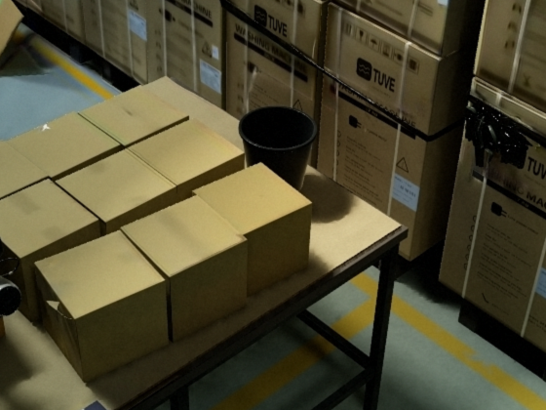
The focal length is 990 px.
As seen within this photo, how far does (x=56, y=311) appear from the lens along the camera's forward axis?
269.8 cm

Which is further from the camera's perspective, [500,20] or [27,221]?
[500,20]

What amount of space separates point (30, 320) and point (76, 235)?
0.922 feet

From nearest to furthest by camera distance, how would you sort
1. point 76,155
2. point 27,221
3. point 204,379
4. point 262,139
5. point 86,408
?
point 86,408 → point 27,221 → point 76,155 → point 262,139 → point 204,379

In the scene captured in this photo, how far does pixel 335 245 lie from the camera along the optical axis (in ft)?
10.438

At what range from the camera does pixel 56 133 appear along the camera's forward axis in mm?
3196

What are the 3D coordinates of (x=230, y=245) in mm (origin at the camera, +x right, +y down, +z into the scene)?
(-118, 113, 2775)

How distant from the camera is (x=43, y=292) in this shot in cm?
274.3

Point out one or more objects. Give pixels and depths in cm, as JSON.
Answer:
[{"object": "brown carton", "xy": [100, 299], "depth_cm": 261.3}]

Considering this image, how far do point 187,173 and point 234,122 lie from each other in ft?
2.380

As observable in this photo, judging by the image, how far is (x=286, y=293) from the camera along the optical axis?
3.003 m

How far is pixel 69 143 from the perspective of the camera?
3151 millimetres

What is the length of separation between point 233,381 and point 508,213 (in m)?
1.259

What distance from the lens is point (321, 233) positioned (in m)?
3.226

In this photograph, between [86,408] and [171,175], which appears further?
[171,175]

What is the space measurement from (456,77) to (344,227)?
33.82 inches

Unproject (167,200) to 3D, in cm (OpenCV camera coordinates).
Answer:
(-31.6, -1.3, 299.5)

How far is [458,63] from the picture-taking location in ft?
12.050
